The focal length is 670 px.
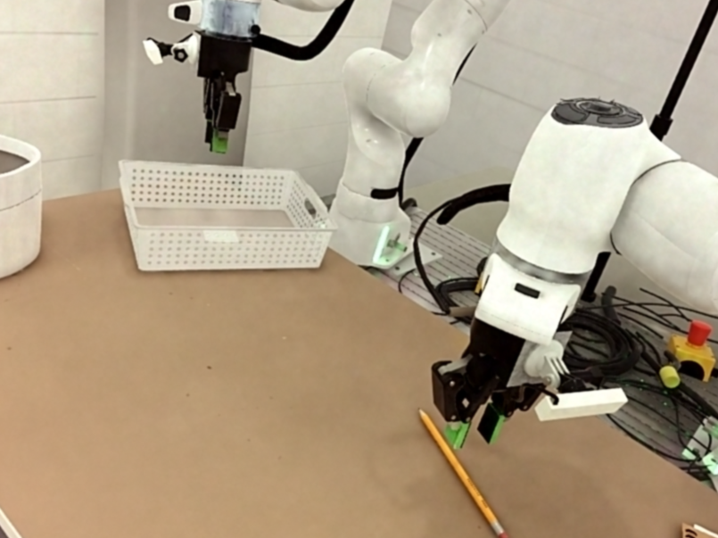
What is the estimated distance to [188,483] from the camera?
0.631 m

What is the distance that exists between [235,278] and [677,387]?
749 mm

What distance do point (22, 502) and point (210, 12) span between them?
678 millimetres

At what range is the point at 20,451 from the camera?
0.620m

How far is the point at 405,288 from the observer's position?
1314 millimetres

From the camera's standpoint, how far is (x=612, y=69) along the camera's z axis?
2506mm

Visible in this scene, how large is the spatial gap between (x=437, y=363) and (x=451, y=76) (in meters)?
0.697

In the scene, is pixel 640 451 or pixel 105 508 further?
pixel 640 451

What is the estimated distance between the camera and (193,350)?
79.7 centimetres

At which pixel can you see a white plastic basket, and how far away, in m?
(227,233), 0.923 m

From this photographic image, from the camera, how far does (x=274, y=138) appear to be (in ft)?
9.538

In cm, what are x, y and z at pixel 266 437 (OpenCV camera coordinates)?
(-9.6, 17.5, 70.2)

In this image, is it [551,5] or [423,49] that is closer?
[423,49]

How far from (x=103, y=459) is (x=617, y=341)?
38.63 inches

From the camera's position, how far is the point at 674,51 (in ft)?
7.724

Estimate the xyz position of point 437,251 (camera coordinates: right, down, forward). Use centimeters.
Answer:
(17.4, -4.0, 149.0)

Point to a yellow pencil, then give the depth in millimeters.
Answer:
(493,523), 661 millimeters

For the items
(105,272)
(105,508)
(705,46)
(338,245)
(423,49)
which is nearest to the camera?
(105,508)

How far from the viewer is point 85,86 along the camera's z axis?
2.136m
